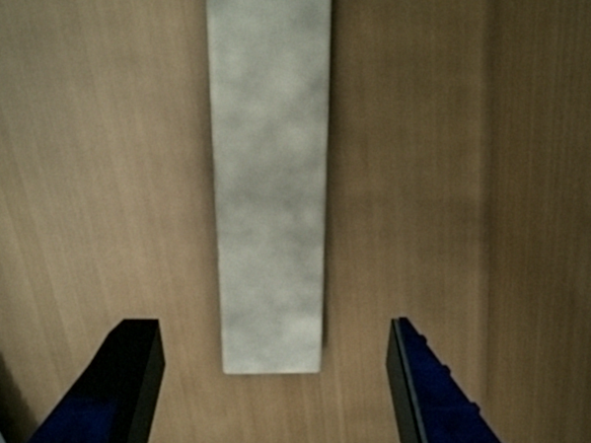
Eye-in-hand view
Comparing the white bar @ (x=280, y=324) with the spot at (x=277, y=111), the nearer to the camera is the spot at (x=277, y=111).
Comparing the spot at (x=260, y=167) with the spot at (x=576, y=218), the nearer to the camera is the spot at (x=576, y=218).
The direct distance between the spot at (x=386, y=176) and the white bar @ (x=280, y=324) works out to 2.1 inches.
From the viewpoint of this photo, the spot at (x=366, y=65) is 6.2 inches away.
